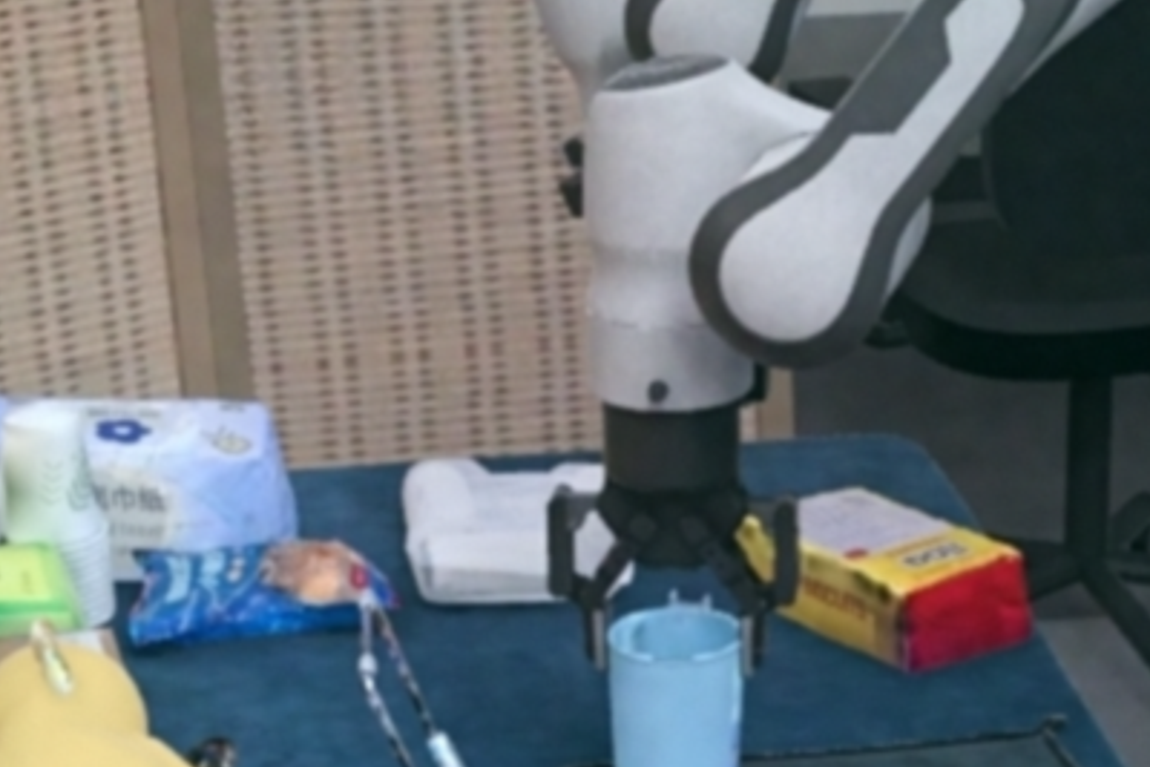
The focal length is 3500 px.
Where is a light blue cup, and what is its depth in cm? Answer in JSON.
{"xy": [651, 650], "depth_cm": 197.3}
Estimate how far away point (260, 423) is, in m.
2.37
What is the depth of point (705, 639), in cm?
196.8
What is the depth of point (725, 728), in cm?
192.9
